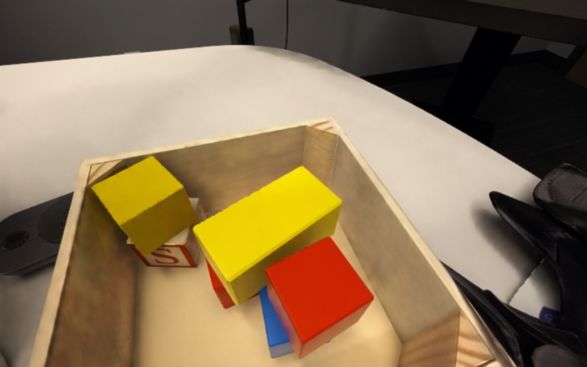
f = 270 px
Identify the one closer to the camera: the spot at pixel 468,248 or the yellow cube at 134,202. the yellow cube at 134,202
What's the distance to the spot at pixel 22,20 from the camera position (millimeters)? Spell it out. one thousand fifty-seven millimetres
Is the gap between the camera and the red cube at 335,293 smaller than 40 millimetres? no
What is the distance between the camera and the long yellow block at 244,228 (millimeters)? Spell it out. one hundred five millimetres
Distance, the long yellow block at 244,228 to the red cube at 335,293 (millimeters)? Spell it out. forty-one millimetres
Length of the straight line joining the spot at pixel 444,7 and the yellow cube at 134,202 (millimeters)? Spell it out. two hundred sixty-two millimetres
